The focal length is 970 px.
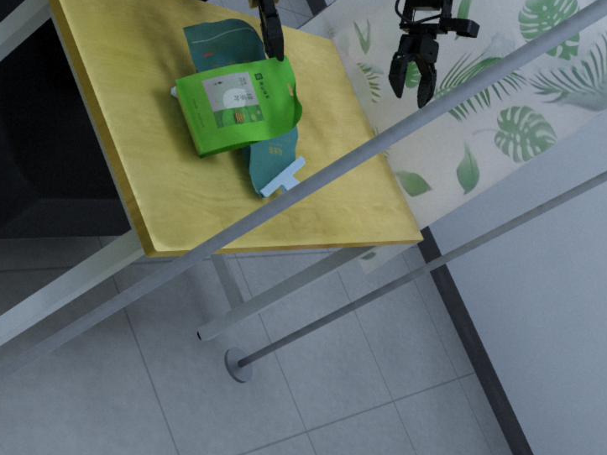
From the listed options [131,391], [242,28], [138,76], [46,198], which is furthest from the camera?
[131,391]

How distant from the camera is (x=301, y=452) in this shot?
2.952 metres

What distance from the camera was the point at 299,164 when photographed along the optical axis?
6.643 feet

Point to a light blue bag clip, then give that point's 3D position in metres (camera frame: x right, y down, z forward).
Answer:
[285, 178], at (-0.036, -0.100, 1.986)

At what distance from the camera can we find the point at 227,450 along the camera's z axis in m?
2.685

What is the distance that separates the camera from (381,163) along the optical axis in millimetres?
2519

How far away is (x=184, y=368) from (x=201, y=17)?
1.039m

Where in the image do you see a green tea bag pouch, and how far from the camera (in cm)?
(265, 105), 186.3 cm

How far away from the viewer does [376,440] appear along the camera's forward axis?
3319mm

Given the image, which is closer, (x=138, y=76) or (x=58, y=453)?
(x=138, y=76)

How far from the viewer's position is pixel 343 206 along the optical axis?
7.325ft

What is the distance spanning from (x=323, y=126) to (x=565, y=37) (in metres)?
1.194

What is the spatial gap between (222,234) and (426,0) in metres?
0.923

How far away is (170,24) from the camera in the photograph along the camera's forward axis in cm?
199.4

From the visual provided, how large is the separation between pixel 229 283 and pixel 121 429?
21.72 inches

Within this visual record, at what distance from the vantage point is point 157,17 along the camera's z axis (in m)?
1.966

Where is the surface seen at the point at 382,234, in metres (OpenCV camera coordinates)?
(0.188, 0.017, 2.326)

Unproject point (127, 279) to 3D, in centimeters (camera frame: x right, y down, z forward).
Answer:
(-48.9, 14.3, 268.2)

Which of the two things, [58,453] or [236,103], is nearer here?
[236,103]
